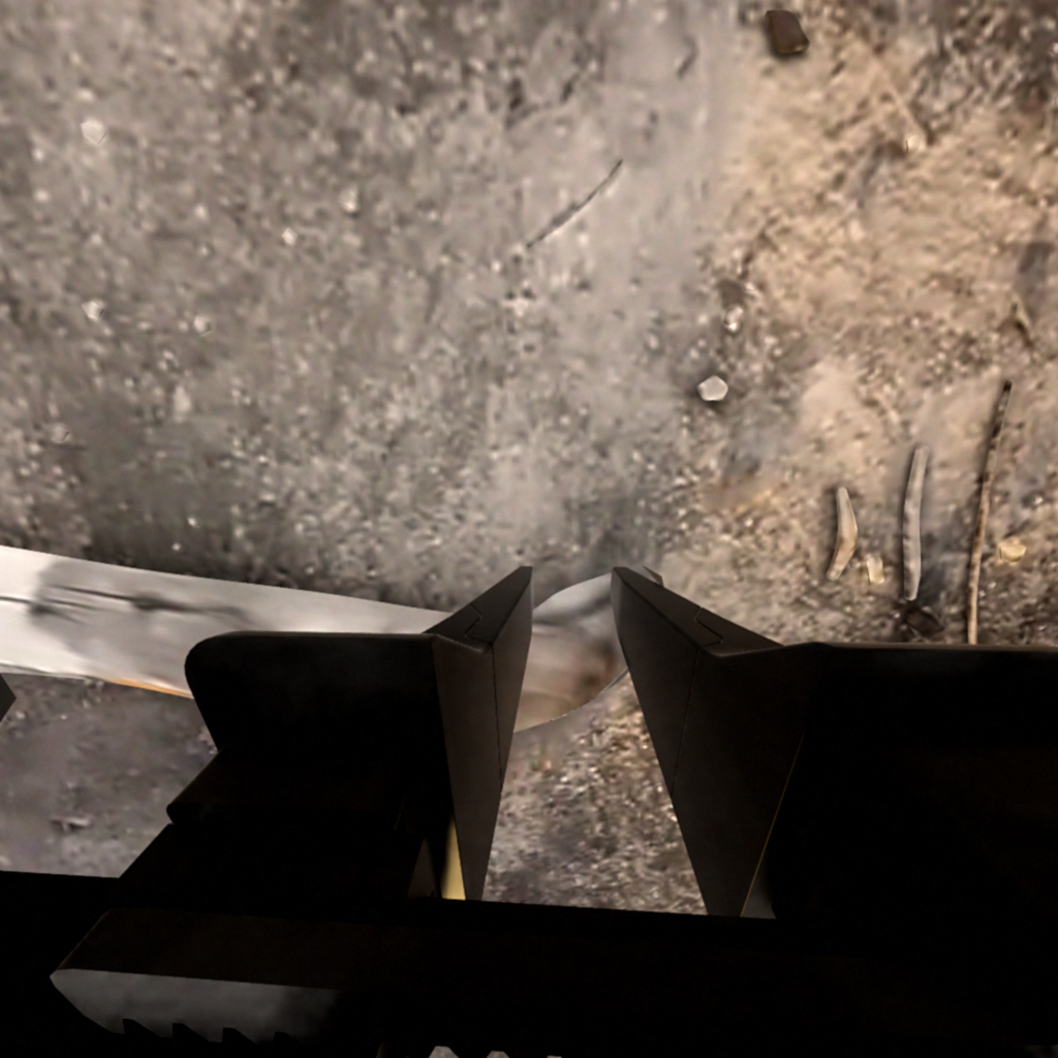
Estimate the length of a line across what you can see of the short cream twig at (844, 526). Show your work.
True size ≈ 4.3 cm
Endpoints: (839, 575), (848, 495)
Apparent size = √((848 − 839)² + (575 − 495)²) = 81 px
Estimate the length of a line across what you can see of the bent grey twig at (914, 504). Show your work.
True size ≈ 8.1 cm
Endpoints: (908, 599), (918, 447)
Apparent size = √((918 − 908)² + (599 − 447)²) = 152 px
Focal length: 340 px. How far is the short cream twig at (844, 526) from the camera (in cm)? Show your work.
Distance from the camera = focal length × true size / apparent size = 340 × 4.3 / 81 = 18.0 cm
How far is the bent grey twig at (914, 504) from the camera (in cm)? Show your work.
Distance from the camera = focal length × true size / apparent size = 340 × 8.1 / 152 = 18.1 cm
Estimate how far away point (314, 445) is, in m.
0.17
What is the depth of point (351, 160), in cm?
14.8
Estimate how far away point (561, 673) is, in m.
0.16
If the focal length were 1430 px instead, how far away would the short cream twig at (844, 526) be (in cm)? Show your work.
Distance from the camera = focal length × true size / apparent size = 1430 × 4.3 / 81 = 75.9 cm
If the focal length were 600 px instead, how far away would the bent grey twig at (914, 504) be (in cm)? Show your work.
Distance from the camera = focal length × true size / apparent size = 600 × 8.1 / 152 = 32.0 cm
